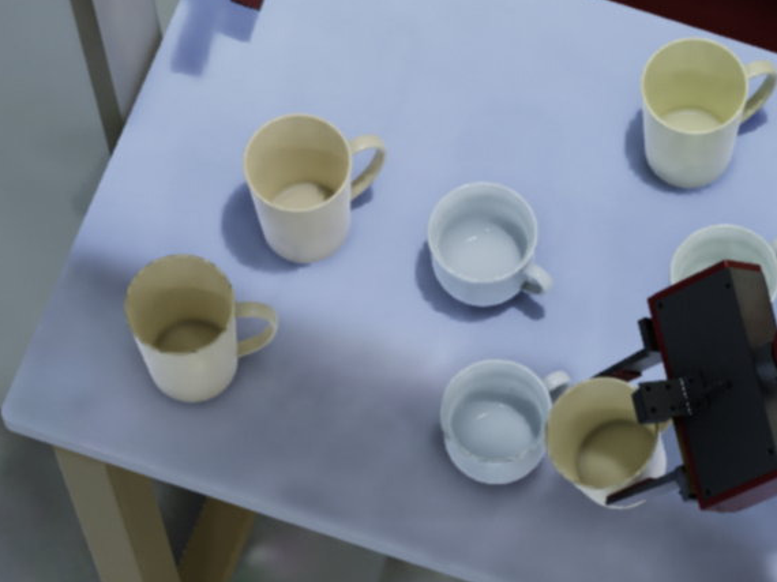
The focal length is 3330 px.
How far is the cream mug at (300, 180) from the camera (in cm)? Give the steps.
Real size ≈ 9.2 cm
Edges: (244, 152), (350, 206)
Size in pixels = √((350 − 244)² + (206 − 152)²) = 119 px
Distance = focal length × real size / size in pixels = 3330 × 9.2 / 119 = 257.4 cm
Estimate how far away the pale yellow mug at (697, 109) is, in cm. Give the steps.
Real size ≈ 8.6 cm
Edges: (642, 75), (737, 133)
Size in pixels = √((737 − 642)² + (133 − 75)²) = 111 px
Distance = focal length × real size / size in pixels = 3330 × 8.6 / 111 = 258.0 cm
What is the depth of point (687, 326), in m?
2.337
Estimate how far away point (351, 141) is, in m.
2.521
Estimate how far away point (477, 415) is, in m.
2.549
